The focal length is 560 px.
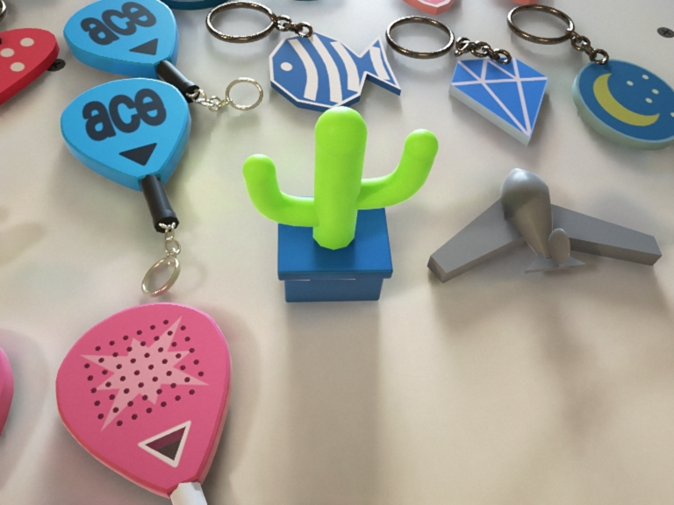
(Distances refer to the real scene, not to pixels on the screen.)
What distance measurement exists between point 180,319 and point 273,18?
0.143 metres

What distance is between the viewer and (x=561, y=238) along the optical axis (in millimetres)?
160

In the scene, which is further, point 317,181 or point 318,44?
point 318,44

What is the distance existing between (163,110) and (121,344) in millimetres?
90

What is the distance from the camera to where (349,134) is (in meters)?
0.120

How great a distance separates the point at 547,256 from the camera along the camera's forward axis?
0.167m

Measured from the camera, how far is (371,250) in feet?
0.503

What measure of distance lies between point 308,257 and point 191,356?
4.0 cm

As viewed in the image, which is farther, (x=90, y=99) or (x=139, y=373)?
(x=90, y=99)

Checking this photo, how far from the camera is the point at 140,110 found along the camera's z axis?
0.644 feet

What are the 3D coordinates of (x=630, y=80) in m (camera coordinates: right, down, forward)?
(0.118, -0.069, 0.225)

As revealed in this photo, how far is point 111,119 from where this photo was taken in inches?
7.60

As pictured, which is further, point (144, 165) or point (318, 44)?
point (318, 44)

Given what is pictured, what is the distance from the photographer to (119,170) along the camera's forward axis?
0.180 metres

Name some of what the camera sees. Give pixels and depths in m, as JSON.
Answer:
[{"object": "blue paddle keychain", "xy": [123, 129], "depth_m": 0.191}]

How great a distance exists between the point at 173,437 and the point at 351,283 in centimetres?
6.0

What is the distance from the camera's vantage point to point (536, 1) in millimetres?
260

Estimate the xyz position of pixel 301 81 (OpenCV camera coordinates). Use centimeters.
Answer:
(-1.4, -6.6, 21.6)
